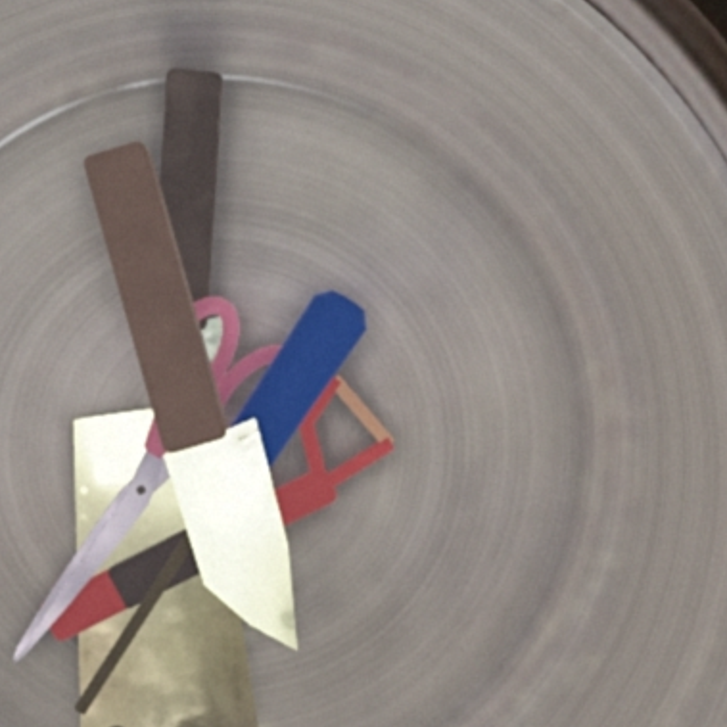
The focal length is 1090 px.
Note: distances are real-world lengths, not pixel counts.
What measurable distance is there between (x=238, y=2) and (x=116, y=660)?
0.29 meters

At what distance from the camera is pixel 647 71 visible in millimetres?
334

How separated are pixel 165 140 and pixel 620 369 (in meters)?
0.23

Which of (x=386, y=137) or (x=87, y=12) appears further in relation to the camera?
(x=386, y=137)

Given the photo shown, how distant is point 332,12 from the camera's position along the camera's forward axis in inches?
17.42

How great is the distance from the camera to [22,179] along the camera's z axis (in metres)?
0.49

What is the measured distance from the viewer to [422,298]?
20.17 inches

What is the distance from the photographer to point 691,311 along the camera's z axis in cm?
40.8

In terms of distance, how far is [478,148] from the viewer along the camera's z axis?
49.4 centimetres

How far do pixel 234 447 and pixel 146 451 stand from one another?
0.05 meters

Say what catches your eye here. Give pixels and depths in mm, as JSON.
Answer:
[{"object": "blue handled screwdriver", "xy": [317, 327], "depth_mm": 476}, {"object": "pink scissors", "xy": [121, 513], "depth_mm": 485}, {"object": "vegetable peeler", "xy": [325, 484], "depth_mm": 495}, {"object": "kitchen knife", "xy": [137, 211], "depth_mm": 466}]

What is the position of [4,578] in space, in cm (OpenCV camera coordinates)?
(-16.8, 10.0, 50.1)

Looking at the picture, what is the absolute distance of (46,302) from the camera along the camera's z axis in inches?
19.60

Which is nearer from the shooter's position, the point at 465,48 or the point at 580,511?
the point at 465,48

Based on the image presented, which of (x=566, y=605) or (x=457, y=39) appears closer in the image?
(x=457, y=39)

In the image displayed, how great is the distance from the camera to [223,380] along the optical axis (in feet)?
1.61

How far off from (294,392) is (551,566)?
0.509ft

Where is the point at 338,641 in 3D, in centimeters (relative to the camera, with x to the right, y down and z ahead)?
(-1.2, 13.3, 51.6)
